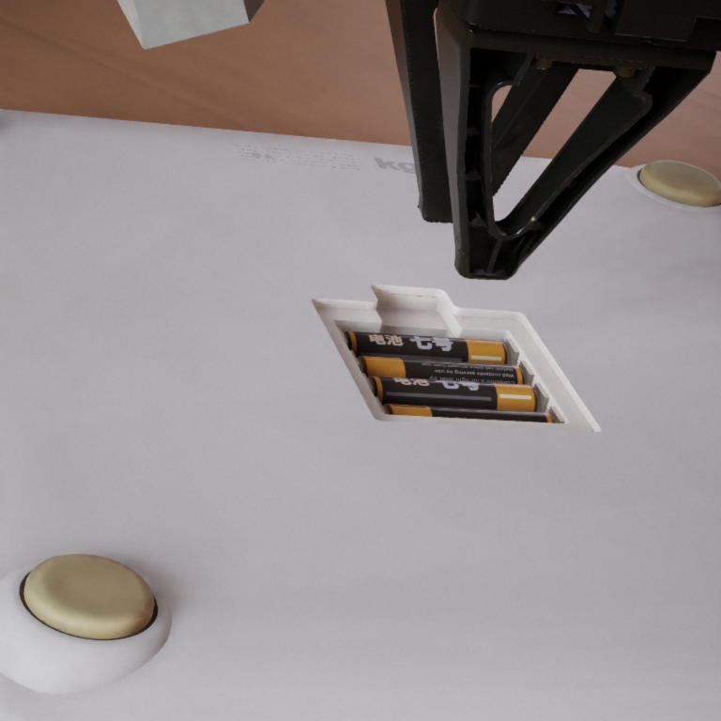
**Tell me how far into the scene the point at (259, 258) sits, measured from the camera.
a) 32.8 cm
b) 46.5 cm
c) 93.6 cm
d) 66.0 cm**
d)

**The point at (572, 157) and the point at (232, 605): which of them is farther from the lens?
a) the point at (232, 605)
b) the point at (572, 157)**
b)

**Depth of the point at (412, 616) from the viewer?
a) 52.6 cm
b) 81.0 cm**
a)

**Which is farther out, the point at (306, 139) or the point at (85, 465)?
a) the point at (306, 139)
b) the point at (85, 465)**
a)

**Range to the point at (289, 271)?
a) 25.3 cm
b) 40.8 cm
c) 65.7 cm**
c)

